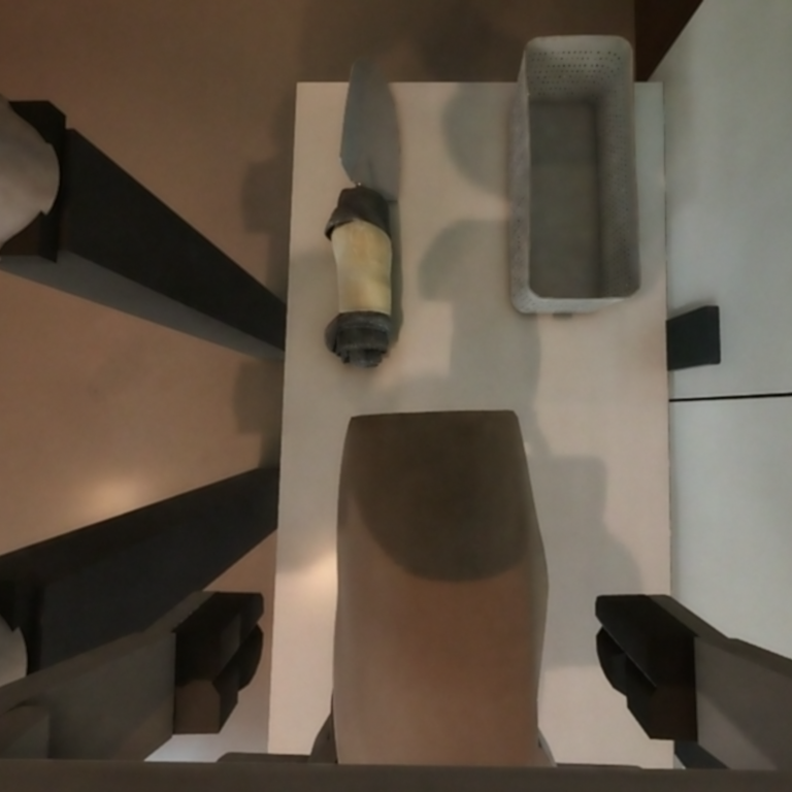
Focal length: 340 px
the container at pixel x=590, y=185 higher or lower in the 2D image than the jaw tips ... higher
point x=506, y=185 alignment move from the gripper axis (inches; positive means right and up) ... (3.8, 11.5)
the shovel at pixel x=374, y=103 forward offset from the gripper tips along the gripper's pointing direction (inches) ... 9.9
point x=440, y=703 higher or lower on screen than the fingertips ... lower
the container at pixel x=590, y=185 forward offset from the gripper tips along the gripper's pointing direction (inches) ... 10.5
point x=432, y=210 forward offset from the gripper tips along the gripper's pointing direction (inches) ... 10.6
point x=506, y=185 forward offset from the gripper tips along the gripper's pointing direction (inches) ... 10.6
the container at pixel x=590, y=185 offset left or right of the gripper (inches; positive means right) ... 7.2
